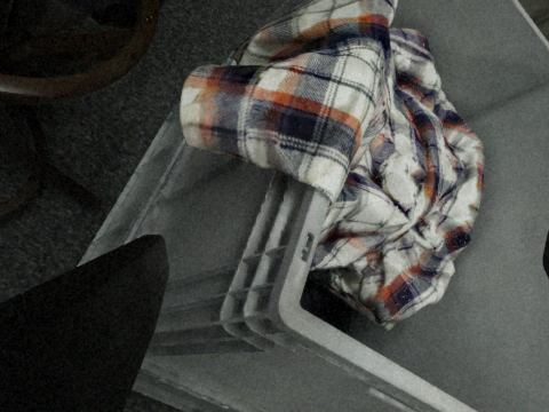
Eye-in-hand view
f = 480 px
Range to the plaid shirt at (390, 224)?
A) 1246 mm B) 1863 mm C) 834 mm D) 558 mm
D
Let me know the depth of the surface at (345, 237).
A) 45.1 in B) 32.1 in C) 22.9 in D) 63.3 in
C
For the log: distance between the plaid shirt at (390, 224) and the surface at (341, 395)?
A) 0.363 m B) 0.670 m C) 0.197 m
C
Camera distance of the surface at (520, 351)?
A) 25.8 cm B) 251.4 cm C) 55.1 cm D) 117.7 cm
C
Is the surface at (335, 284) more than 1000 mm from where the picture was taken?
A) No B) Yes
A
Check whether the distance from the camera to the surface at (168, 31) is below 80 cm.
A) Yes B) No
B
